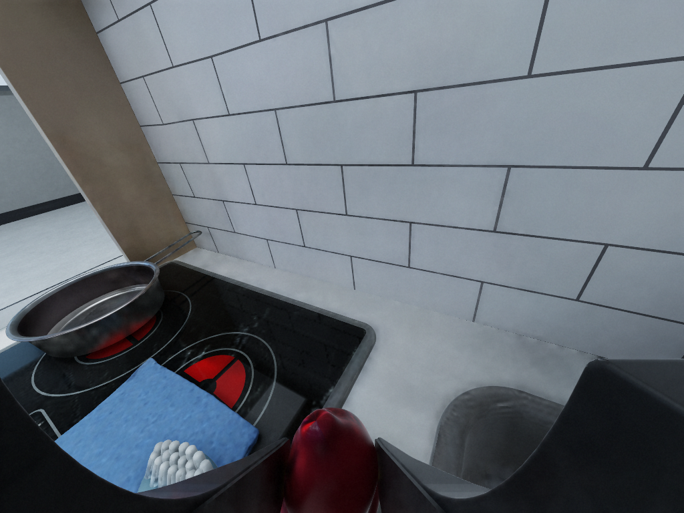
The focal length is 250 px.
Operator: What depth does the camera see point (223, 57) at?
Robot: About 0.177 m.
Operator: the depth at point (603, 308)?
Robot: About 0.140 m.
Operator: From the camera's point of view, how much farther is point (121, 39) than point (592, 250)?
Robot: About 0.087 m.
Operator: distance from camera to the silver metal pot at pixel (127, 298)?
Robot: About 0.250 m.
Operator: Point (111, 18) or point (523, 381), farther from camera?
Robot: Point (111, 18).
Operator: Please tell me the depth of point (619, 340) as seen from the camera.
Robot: About 0.145 m.
